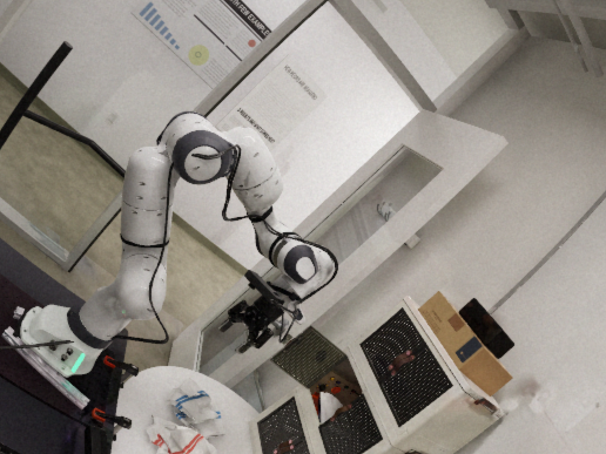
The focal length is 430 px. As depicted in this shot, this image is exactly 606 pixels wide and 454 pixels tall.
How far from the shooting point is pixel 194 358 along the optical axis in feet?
7.90

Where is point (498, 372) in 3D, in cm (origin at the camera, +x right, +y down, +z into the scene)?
(60.7, 45.9, 121.2)

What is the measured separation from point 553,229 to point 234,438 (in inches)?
58.35

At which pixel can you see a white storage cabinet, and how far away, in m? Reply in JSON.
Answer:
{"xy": [406, 422], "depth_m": 1.160}

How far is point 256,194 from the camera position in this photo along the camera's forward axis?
900mm

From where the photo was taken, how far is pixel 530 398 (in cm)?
121.5

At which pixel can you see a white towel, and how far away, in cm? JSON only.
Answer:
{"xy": [175, 440], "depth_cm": 116.0}

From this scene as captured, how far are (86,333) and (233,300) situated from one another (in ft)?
5.63

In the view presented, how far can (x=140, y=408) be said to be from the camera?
1238 millimetres

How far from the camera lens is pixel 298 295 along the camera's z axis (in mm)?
1102

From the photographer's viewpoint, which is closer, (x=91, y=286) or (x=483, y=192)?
(x=483, y=192)

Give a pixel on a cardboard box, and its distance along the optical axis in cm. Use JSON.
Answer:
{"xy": [470, 359], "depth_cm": 114.9}

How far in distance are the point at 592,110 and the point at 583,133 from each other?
0.500ft

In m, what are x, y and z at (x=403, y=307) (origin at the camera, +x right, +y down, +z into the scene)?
(0.348, 0.283, 1.468)

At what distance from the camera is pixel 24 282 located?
108.6 centimetres

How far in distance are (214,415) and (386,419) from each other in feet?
1.96

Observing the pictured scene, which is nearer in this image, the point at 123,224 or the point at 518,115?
the point at 123,224

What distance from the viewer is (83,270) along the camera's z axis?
2.64 meters

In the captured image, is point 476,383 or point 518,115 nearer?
point 476,383

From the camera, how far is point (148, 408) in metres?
1.27
